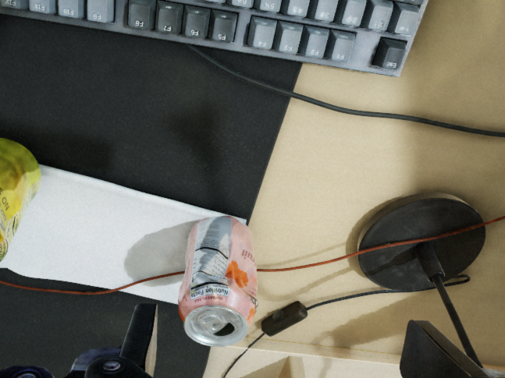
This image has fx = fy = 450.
the pink can at pixel 211,295 tip-to-tip length (centimeters): 12.1
closer to viewer the pink can at pixel 211,295 vs the black cord switch at pixel 293,309: pink can
